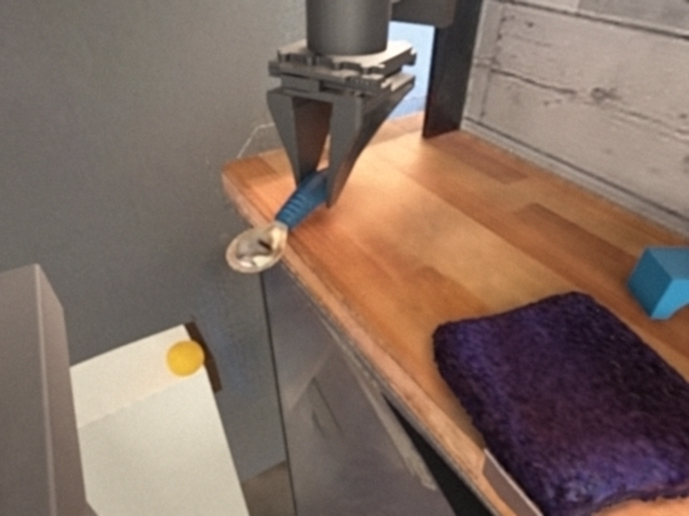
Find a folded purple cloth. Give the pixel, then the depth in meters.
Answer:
(553, 399), 0.211 meters

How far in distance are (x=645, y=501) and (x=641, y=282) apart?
134mm

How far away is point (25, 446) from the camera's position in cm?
13.6

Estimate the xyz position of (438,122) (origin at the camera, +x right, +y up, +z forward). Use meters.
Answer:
(0.094, 0.136, 0.455)

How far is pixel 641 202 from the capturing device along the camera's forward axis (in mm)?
347

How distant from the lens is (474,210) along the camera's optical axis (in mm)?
358

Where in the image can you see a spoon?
(267,247)

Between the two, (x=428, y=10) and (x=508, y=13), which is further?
(x=508, y=13)

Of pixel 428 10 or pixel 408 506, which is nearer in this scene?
pixel 408 506

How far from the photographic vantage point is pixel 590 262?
1.009 feet

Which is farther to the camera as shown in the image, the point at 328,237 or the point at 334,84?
the point at 328,237

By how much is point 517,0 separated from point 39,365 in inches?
16.32

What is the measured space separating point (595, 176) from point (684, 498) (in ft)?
0.837

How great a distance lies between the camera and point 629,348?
0.234m

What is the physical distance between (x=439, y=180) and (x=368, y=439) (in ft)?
0.720

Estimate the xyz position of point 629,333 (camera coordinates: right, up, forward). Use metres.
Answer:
(0.151, -0.040, 0.241)

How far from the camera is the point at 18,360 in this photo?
0.528ft

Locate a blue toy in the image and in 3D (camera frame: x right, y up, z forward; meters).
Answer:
(661, 289), at (0.178, -0.018, 0.255)

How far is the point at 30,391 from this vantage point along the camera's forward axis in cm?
15.1

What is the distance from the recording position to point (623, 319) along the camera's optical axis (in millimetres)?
267
